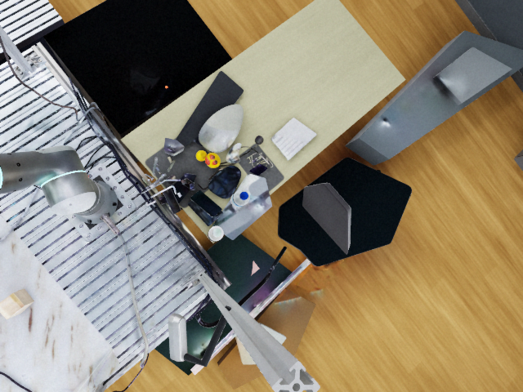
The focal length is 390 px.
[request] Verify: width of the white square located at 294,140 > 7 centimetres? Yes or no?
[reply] yes
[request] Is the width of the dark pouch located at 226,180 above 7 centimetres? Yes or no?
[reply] yes
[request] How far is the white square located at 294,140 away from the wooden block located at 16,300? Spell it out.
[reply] one hundred nineteen centimetres
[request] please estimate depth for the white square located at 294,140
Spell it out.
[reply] one hundred seventy centimetres
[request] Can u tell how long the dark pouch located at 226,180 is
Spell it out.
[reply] fourteen centimetres
